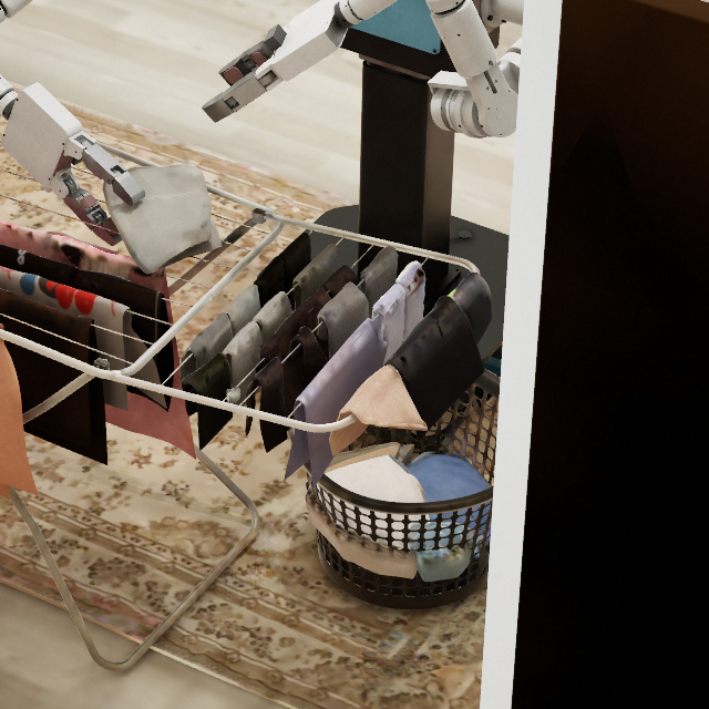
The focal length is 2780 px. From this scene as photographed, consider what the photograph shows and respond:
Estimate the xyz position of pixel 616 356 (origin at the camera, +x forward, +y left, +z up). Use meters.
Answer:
(3.206, -0.302, -0.002)

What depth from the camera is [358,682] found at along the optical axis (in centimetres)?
501.9

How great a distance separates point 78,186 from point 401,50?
66.4 centimetres

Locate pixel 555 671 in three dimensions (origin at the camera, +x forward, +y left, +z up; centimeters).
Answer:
(354.1, -25.6, -40.5)

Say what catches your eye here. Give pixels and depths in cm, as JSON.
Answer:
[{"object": "black cloth", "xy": [448, 367], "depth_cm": 454.4}, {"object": "dark gray cloth", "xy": [469, 290], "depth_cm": 461.4}, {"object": "metal drying rack", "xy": [99, 370], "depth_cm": 454.1}, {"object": "black laundry basket", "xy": [365, 591], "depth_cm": 516.4}]

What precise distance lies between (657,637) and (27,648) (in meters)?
1.94

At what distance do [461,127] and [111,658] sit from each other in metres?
1.18

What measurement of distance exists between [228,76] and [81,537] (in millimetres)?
1037

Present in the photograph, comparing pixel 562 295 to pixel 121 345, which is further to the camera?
pixel 121 345

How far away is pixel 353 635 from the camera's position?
511.9cm

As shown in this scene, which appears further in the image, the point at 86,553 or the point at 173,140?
the point at 173,140

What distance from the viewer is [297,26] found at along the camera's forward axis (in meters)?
4.66

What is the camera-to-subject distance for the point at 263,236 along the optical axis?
6151mm

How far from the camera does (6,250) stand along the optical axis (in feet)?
15.94

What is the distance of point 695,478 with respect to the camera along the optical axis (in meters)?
3.24

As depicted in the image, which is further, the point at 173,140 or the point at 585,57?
the point at 173,140

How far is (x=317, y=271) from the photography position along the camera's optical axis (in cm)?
473.3

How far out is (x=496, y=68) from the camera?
15.335 feet
